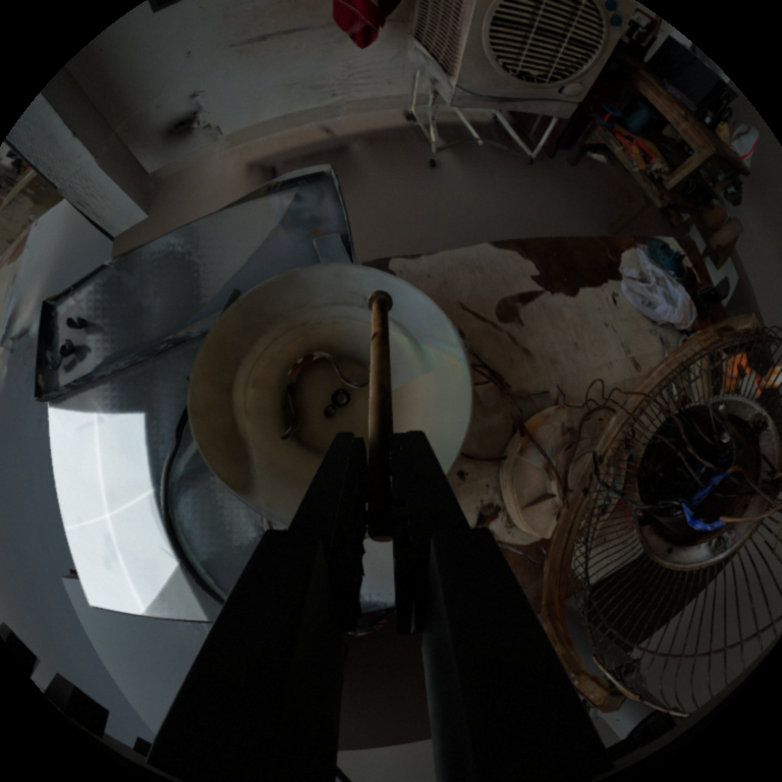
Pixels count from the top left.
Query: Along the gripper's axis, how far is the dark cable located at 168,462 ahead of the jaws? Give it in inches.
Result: 5.1 inches
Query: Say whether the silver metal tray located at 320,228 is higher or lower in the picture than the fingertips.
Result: Higher
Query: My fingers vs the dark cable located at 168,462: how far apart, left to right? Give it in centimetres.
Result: 17.6 centimetres left
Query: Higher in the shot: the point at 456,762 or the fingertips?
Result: The fingertips
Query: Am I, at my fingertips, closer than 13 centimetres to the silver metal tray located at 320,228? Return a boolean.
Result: False
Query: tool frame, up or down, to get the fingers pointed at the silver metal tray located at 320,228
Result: Up
